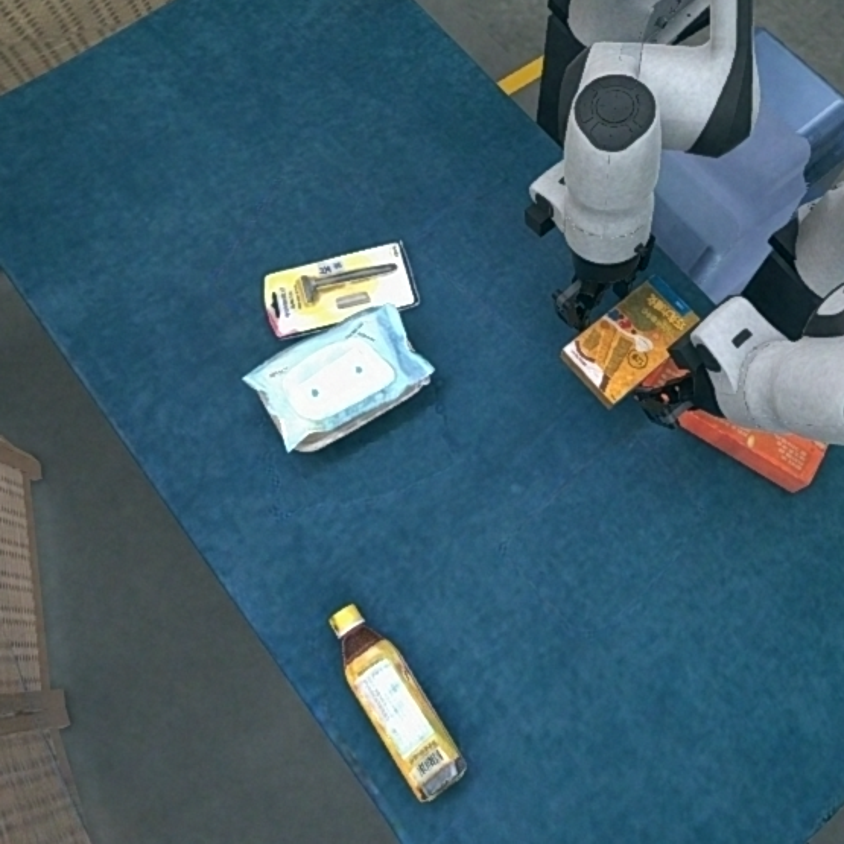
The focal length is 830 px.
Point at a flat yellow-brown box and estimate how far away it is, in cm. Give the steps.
Position in the image: (596, 352)
Endpoints: (583, 381), (679, 299)
Apparent size = sqrt((679 - 583)^2 + (381 - 299)^2) = 126 px
True size: about 15.4 cm
Depth = focal length * true size / apparent size = 830 * 15.4 / 126 = 101.4 cm
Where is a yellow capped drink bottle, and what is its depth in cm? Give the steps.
Position in the image: (400, 730)
Endpoints: (374, 724), (423, 694)
Apparent size = sqrt((423 - 374)^2 + (724 - 694)^2) = 57 px
True size: about 5.9 cm
Depth = focal length * true size / apparent size = 830 * 5.9 / 57 = 85.9 cm
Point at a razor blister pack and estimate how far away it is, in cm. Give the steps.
Position in the image: (352, 294)
Endpoints: (266, 307), (405, 272)
Apparent size = sqrt((405 - 266)^2 + (307 - 272)^2) = 143 px
True size: about 18.9 cm
Depth = focal length * true size / apparent size = 830 * 18.9 / 143 = 109.7 cm
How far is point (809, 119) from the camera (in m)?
1.181
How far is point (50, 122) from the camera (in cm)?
119.5
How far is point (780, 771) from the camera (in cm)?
91.7
